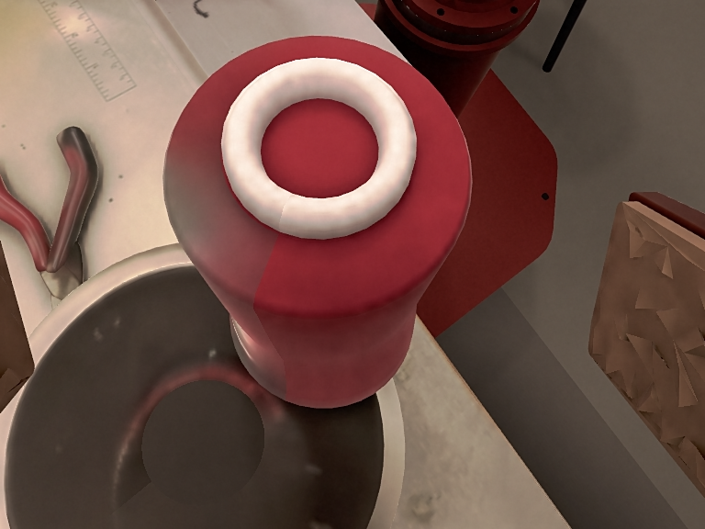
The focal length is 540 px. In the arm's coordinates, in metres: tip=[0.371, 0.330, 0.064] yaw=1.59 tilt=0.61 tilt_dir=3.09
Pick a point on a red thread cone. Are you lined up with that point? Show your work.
Red thread cone: pixel (284, 137)
Spot straight below the gripper: (307, 333)
Offset right in the picture ≈ -0.004 m
Offset up in the picture ≈ 0.018 m
Picture right, in the arm's axes = (cos(yaw), sin(yaw)) = (cos(1.59), sin(1.59)) = (-0.019, 1.000)
Picture up, in the arm's axes = (-sin(yaw), cos(yaw)) = (-1.000, -0.019)
Move = offset right * picture right + offset up * picture up = -0.004 * (-0.019, 1.000) + 0.018 * (-1.000, -0.019) = (-0.018, -0.004) m
Target = tip + move = (0.371, 0.330) + (-0.018, -0.004) = (0.353, 0.326) m
Distance to move = sqrt((-0.018)^2 + (-0.004)^2) = 0.018 m
Lined up (within 0.02 m)? 0.018 < 0.02, so yes
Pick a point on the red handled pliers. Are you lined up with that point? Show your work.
Red handled pliers: pixel (72, 141)
Spot straight below the gripper: (307, 333)
Offset right in the picture ≈ -0.131 m
Offset up in the picture ≈ 0.120 m
Picture right, in the arm's axes = (cos(yaw), sin(yaw)) = (cos(1.59), sin(1.59)) = (-0.019, 1.000)
Picture up, in the arm's axes = (-sin(yaw), cos(yaw)) = (-1.000, -0.019)
Move = offset right * picture right + offset up * picture up = -0.131 * (-0.019, 1.000) + 0.120 * (-1.000, -0.019) = (-0.118, -0.133) m
Target = tip + move = (0.371, 0.330) + (-0.118, -0.133) = (0.253, 0.197) m
Distance to move = sqrt((-0.118)^2 + (-0.133)^2) = 0.178 m
Lined up (within 0.02 m)? 0.178 >= 0.02, so no
